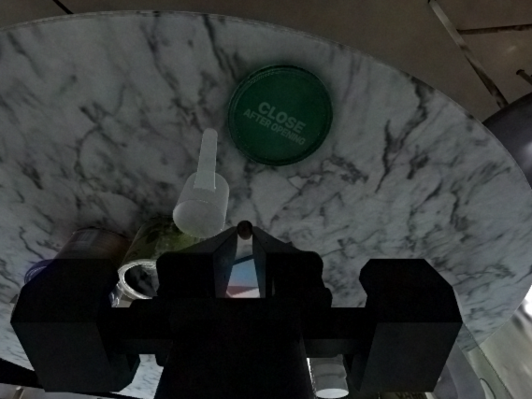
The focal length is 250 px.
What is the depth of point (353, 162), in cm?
23.5
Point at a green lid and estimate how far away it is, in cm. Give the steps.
Pixel: (272, 105)
Edge pixels: (227, 114), (332, 114)
Span in pixels = 332 - 227 = 105 px
Physical span ≈ 8.6 cm
Depth = focal length * physical span / span in pixels = 250 * 8.6 / 105 = 20.5 cm
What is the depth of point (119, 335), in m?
0.108
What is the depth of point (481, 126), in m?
0.212
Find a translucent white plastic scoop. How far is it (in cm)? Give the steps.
Pixel: (194, 205)
Edge pixels: (188, 177), (228, 192)
Span in pixels = sqrt((228 - 188)^2 + (192 - 177)^2) = 43 px
Physical span ≈ 4.1 cm
Depth = focal length * physical span / span in pixels = 250 * 4.1 / 43 = 23.8 cm
